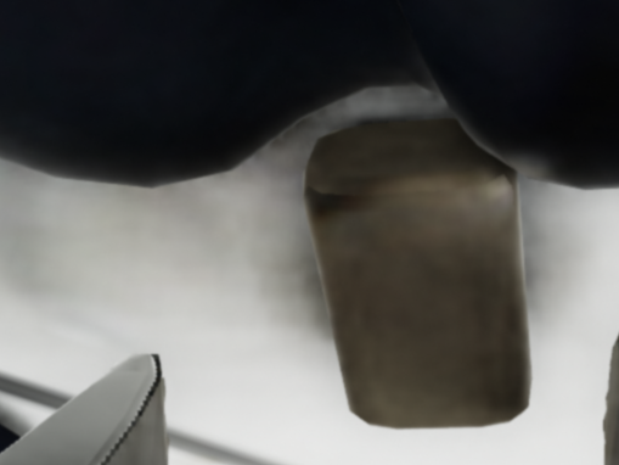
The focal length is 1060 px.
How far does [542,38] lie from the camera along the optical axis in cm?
7.4

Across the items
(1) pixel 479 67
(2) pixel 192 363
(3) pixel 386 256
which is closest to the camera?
(1) pixel 479 67

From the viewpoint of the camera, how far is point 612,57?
0.075m

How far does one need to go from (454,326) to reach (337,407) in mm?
31

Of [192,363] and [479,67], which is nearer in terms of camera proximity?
[479,67]

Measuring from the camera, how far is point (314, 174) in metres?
0.096

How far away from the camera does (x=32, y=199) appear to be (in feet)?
0.364

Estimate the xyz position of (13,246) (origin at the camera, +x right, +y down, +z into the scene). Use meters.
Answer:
(-0.032, 0.001, 0.115)

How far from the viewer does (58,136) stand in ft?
0.281

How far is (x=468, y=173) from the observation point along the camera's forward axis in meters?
0.091

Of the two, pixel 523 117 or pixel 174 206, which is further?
pixel 174 206

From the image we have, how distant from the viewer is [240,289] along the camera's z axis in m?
0.117

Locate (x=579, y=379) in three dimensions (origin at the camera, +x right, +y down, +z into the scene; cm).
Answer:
(3.1, 1.7, 12.2)

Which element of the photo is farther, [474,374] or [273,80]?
[474,374]

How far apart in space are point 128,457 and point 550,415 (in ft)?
0.201

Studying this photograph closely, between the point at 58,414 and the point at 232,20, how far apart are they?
0.033 m

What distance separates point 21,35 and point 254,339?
54 mm

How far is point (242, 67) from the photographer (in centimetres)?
8.1

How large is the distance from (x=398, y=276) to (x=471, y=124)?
0.020 metres

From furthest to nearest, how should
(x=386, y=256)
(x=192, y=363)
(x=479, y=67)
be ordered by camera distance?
1. (x=192, y=363)
2. (x=386, y=256)
3. (x=479, y=67)

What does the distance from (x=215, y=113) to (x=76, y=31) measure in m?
0.013

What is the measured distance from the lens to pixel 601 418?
0.412 ft

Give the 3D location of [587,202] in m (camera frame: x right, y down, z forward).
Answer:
(0.028, -0.003, 0.106)
